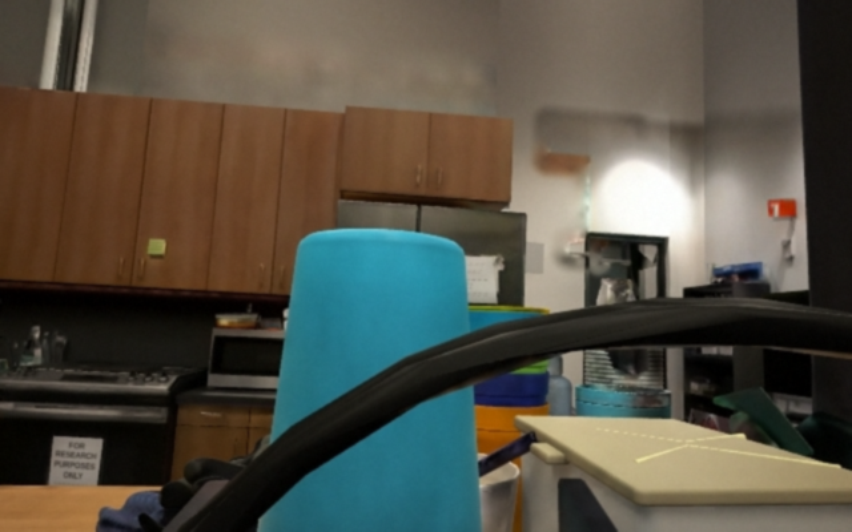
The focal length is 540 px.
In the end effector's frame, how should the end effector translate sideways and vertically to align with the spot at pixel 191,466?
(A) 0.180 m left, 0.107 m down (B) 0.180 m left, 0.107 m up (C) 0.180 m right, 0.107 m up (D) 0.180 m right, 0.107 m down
(A) 0.180 m left, 0.107 m down
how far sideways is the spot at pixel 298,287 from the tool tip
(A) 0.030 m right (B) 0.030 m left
(B) 0.030 m left
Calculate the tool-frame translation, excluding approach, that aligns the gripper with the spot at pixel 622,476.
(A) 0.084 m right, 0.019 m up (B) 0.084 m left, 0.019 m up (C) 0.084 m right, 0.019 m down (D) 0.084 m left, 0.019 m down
(C) 0.084 m right, 0.019 m down
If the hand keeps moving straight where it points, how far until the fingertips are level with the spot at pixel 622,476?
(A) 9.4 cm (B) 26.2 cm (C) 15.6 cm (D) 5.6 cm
(D) 5.6 cm
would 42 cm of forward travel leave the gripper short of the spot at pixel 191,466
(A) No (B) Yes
(A) No
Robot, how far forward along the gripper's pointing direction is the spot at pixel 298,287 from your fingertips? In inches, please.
0.3 in
